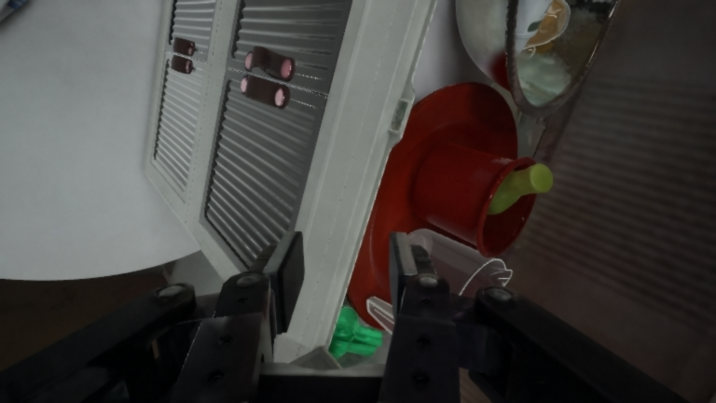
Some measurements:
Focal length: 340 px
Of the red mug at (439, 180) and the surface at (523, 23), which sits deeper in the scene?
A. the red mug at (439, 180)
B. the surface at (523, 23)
A
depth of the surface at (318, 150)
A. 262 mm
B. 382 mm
A
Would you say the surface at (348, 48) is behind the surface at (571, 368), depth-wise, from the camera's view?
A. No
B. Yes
B
